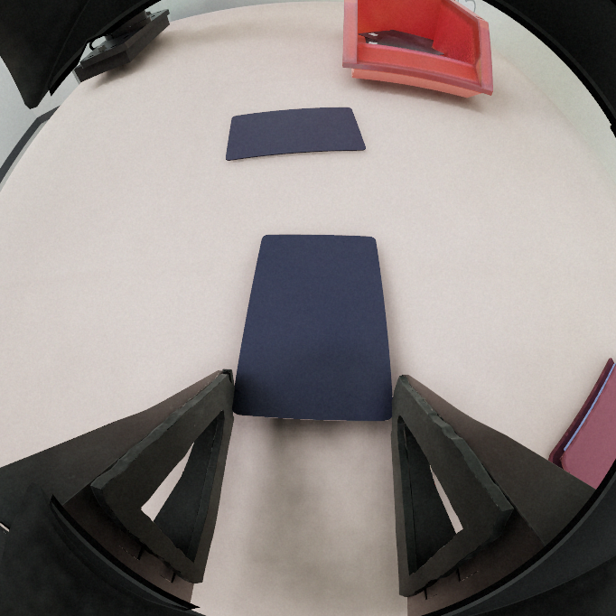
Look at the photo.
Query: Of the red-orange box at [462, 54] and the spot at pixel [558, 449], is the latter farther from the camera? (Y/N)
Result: N
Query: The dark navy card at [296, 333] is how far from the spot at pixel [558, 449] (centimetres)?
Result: 13.3 centimetres
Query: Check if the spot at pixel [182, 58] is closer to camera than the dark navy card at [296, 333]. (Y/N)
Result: N
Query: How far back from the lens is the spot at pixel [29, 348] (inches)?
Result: 4.9 inches
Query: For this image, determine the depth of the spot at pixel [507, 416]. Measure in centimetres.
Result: 11.0 centimetres
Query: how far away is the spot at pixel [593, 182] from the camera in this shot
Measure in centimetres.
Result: 17.5 centimetres
